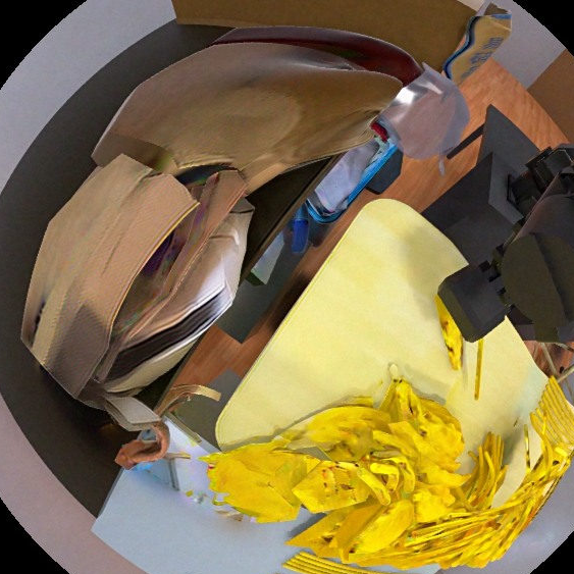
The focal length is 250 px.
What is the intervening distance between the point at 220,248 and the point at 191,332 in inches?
2.74

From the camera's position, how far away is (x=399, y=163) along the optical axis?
74.4 cm

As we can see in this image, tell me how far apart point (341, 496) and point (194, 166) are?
324 millimetres

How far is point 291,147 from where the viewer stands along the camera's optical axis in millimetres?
168

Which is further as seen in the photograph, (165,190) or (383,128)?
(383,128)

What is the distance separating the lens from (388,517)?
0.14 m

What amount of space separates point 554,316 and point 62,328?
34.9 cm

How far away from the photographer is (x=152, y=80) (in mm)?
230

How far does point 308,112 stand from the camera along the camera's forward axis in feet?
0.46

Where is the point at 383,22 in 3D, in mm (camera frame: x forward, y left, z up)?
(183, -123, 362)

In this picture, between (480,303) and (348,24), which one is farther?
(348,24)

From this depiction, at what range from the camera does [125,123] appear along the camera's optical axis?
0.633ft

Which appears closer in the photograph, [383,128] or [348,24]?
[348,24]

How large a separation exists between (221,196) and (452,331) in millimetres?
275

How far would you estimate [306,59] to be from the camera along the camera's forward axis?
0.643 feet

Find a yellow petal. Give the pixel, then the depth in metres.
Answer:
(438,474), 0.156 metres

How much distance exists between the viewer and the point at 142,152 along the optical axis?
0.602 ft

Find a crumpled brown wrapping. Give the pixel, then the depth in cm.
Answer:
(168, 261), 19.7 cm

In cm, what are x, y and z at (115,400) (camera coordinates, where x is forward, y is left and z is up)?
(20.1, 18.2, -11.6)
